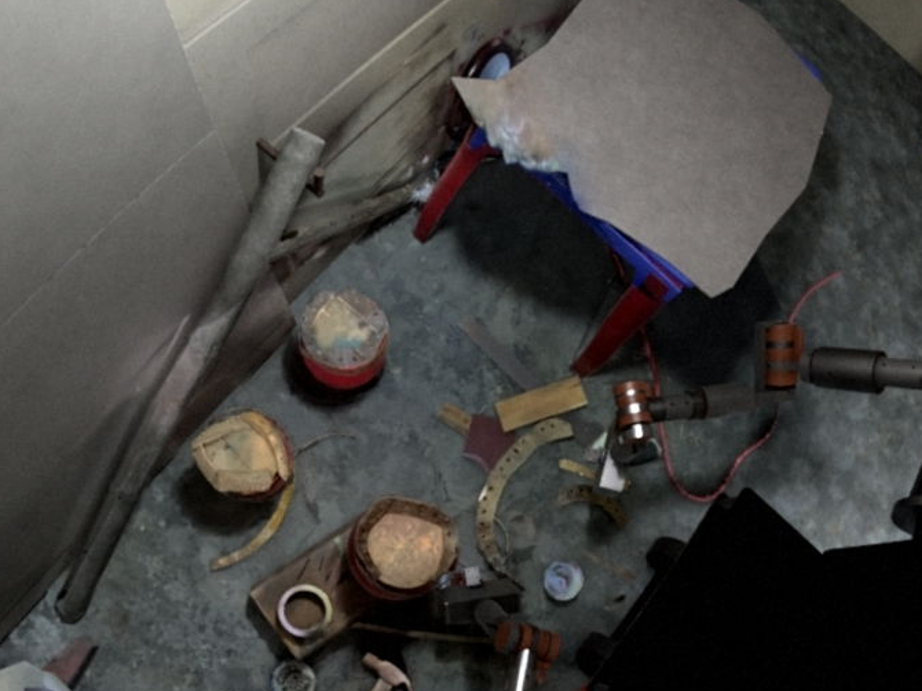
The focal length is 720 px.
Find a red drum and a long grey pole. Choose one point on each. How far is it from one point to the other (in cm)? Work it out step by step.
Red drum: pixel (346, 331), depth ~ 137.4 cm
Long grey pole: pixel (168, 399), depth ~ 114.9 cm
Gap in the image plane ~ 29.9 cm
Depth gap = 137.4 - 114.9 = 22.5 cm
Straight-line distance = sqrt(gap in the image plane**2 + depth gap**2) = sqrt(29.9**2 + 22.5**2) = 37.4 cm
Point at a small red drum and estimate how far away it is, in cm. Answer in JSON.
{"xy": [424, 534], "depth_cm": 115.5}
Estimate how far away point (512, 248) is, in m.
1.733
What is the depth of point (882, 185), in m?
2.014
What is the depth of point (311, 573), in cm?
131.2
